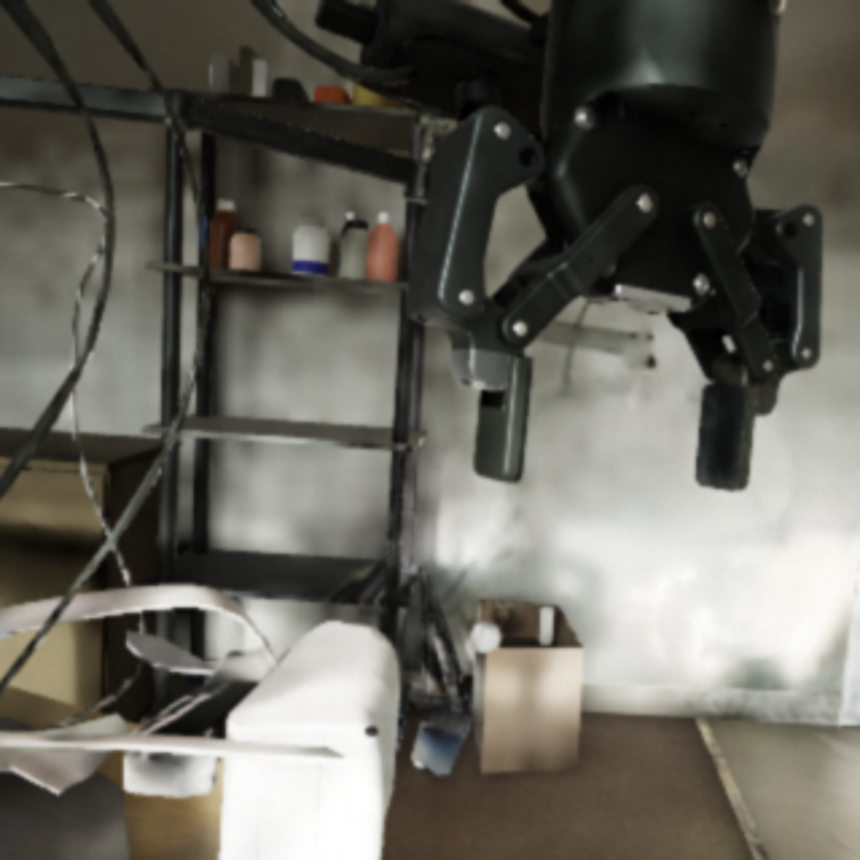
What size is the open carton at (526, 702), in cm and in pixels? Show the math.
Actual size: about 42.7 cm
Edge pixels: (526, 602), (526, 771)
Size in pixels = 771 - 602 = 169 px
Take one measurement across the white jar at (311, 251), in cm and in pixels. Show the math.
Actual size: about 12.1 cm
Edge pixels: (311, 218), (311, 273)
Size in pixels = 273 - 218 = 55 px
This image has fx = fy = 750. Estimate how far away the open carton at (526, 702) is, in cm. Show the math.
Distance from the camera = focal length * actual size / size in pixels = 750 * 42.7 / 169 = 189.5 cm
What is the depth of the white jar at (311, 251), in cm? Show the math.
Distance from the camera = focal length * actual size / size in pixels = 750 * 12.1 / 55 = 165.0 cm
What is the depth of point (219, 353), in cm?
195.5
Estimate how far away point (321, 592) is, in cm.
172.9
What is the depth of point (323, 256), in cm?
166.3
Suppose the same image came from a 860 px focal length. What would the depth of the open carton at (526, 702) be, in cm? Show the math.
Distance from the camera = focal length * actual size / size in pixels = 860 * 42.7 / 169 = 217.3 cm
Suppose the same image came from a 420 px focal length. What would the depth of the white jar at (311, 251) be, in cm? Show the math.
Distance from the camera = focal length * actual size / size in pixels = 420 * 12.1 / 55 = 92.4 cm
